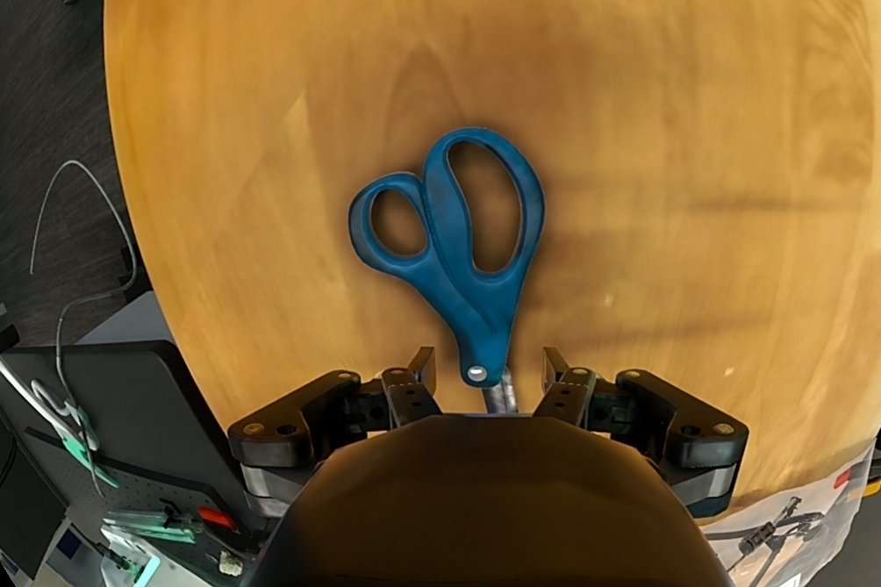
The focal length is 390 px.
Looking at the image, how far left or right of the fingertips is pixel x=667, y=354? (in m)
right by 0.098
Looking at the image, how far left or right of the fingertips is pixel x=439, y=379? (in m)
left by 0.027
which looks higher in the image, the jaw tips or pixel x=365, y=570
The jaw tips.
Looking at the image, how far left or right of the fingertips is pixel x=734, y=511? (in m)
right by 0.228
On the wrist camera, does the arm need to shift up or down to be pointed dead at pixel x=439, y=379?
down
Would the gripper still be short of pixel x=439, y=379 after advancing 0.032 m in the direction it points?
No.
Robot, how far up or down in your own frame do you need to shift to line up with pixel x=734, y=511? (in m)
down by 0.183
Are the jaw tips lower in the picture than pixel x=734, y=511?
No.
